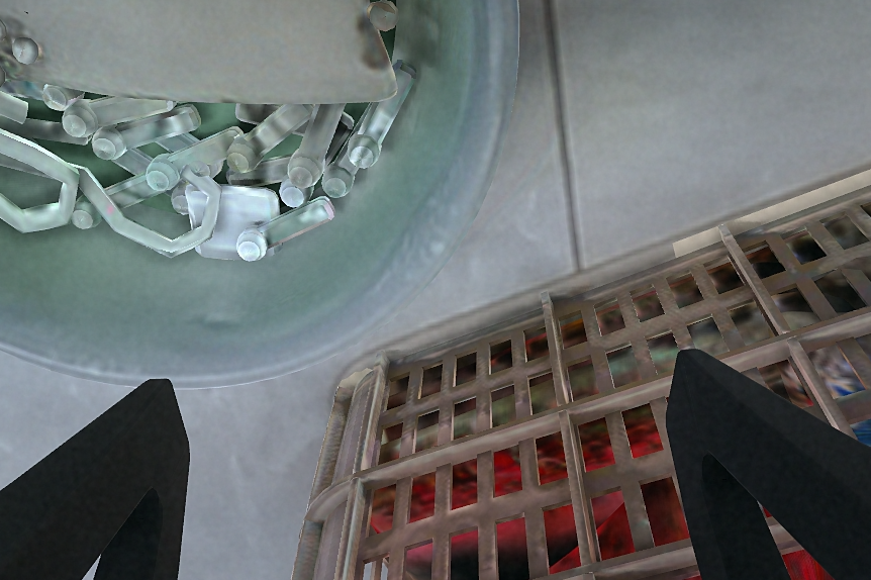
I need to know which of pixel (x=613, y=315) and pixel (x=339, y=194) is closer to the gripper fingertips.
=> Pixel (x=339, y=194).
Relative to the hand, does the plastic basket at (x=357, y=438) fall on the left or right?
=> Left.
How far does the hook at (x=42, y=213) sit to either side of the jaws? [cm] Round it. Write numbers in words.
=> Left by sixteen centimetres.
tcp to the plastic basket at (x=357, y=438) along the approach axis, how far
[cm] Round it. Write numbers in words.
=> Twenty-one centimetres.
